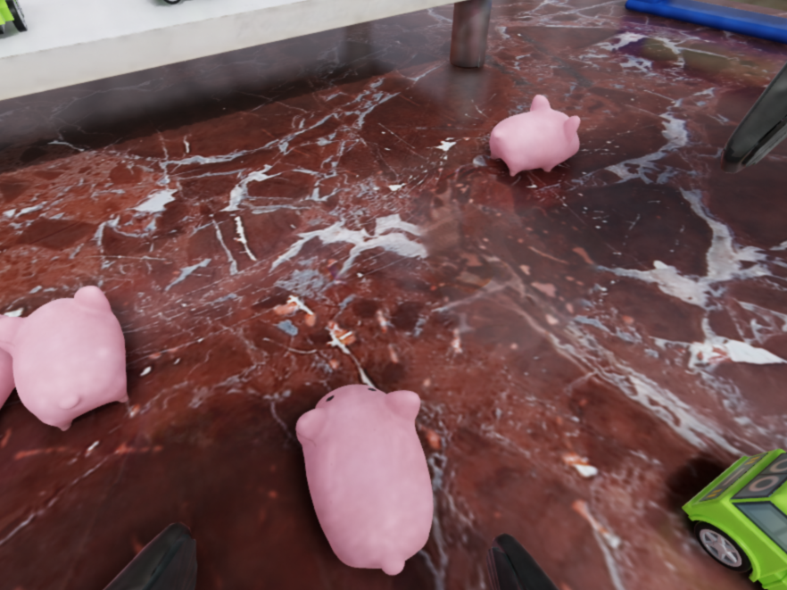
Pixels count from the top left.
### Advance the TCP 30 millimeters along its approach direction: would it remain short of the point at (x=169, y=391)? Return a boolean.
true

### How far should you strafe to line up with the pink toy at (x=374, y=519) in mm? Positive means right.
7

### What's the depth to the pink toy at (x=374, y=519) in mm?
96

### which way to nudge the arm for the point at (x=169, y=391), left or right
left

